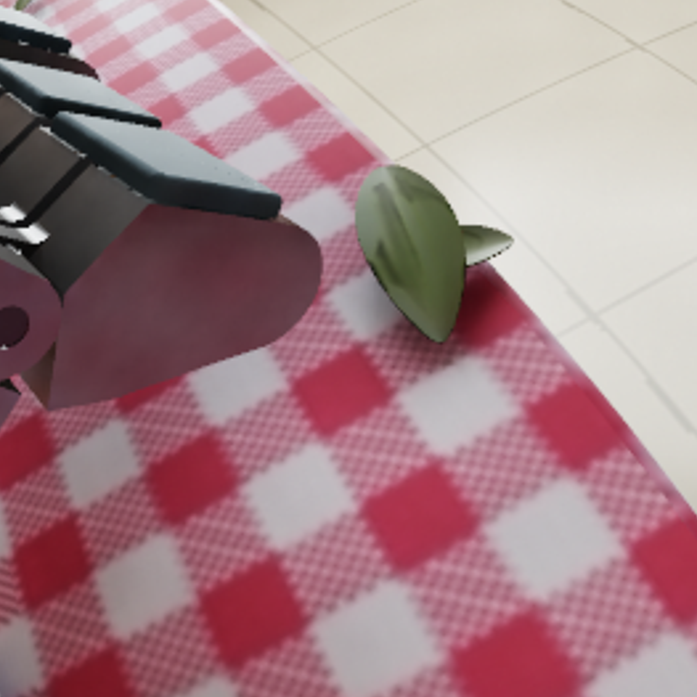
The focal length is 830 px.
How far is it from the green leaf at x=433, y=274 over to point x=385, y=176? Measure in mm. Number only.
22

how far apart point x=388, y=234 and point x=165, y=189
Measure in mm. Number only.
47

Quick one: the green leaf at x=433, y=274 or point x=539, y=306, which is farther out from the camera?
point x=539, y=306

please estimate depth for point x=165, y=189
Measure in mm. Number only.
71

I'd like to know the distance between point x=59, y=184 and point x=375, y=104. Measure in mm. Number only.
1428

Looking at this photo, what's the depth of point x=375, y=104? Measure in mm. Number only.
1439

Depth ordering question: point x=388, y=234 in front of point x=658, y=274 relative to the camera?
Yes

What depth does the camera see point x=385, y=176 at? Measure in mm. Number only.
123

